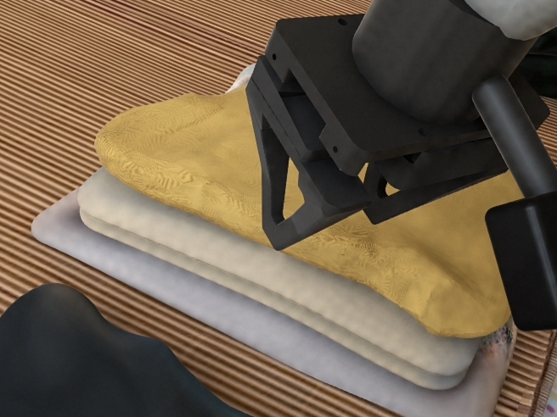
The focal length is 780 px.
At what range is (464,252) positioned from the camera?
47.3 centimetres

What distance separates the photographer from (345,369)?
0.49 metres

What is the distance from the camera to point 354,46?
0.927 feet

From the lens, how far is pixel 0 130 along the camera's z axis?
652 millimetres

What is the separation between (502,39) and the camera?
246 millimetres

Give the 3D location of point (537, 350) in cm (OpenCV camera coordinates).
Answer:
(17.9, 9.8, 53.1)

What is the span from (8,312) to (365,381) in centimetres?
21.2

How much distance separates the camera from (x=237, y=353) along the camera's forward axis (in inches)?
19.47

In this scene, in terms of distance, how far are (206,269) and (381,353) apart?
122mm

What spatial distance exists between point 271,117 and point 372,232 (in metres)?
0.19

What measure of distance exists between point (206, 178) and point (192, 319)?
0.10 metres

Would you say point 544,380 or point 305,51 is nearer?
point 305,51

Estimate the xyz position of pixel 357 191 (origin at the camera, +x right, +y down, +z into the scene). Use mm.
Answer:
(29, -6, 282)

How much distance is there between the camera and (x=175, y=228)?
50.1 centimetres

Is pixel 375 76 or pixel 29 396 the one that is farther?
pixel 29 396

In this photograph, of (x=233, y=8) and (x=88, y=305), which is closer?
(x=88, y=305)

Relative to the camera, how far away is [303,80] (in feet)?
0.88

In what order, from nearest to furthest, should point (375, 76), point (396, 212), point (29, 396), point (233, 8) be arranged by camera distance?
1. point (375, 76)
2. point (396, 212)
3. point (29, 396)
4. point (233, 8)

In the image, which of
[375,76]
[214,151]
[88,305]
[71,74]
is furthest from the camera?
[71,74]

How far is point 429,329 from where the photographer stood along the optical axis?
0.45m

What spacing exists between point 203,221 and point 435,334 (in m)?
0.16

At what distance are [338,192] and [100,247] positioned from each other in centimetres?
30.0

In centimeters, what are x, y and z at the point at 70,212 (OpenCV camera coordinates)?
(-14.6, 0.2, 55.6)
